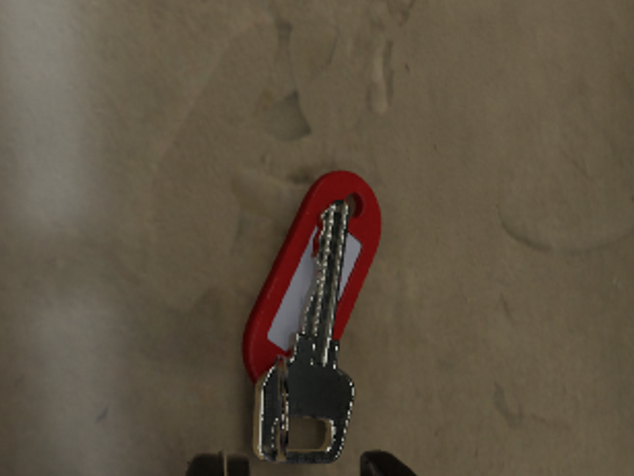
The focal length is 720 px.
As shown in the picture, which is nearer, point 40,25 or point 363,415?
point 40,25

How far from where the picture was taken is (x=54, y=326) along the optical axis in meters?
0.11

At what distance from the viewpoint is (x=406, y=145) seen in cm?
16.8

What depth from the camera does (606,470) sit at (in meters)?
0.23

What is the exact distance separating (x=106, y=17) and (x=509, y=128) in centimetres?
11.7

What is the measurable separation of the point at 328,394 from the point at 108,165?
0.207ft

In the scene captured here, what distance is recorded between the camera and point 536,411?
0.670 ft

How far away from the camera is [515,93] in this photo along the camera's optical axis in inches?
7.80

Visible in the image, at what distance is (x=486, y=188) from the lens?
189 millimetres

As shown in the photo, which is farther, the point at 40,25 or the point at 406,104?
the point at 406,104

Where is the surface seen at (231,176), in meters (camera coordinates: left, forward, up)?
(0.016, 0.133, 0.012)

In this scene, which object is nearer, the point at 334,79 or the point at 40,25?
the point at 40,25

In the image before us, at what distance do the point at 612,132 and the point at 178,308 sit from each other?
162 millimetres

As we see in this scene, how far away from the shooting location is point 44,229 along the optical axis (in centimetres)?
10.8

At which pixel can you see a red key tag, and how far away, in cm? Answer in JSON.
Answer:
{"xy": [328, 275], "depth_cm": 14.5}

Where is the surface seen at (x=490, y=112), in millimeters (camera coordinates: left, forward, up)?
(-43, 190, 32)

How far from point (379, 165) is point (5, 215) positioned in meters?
0.09

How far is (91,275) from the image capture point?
0.372 feet
